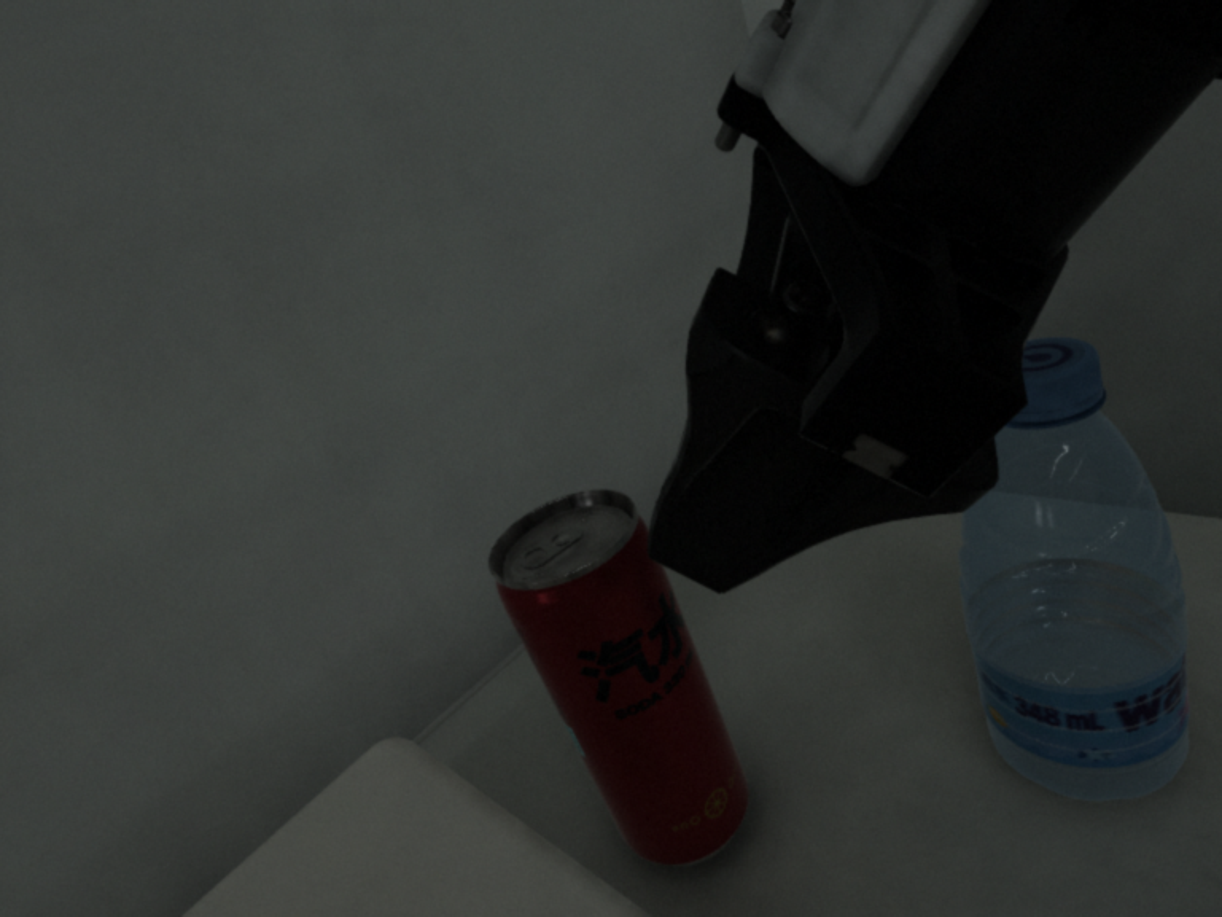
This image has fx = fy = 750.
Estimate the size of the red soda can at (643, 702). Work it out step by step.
Real size ≈ 14.9 cm
Edges: (544, 504), (717, 851)
Size in the image = √((717 − 544)² + (851 − 504)²) = 388 px
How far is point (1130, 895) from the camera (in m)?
0.239
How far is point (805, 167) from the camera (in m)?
0.121
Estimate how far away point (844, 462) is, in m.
0.140
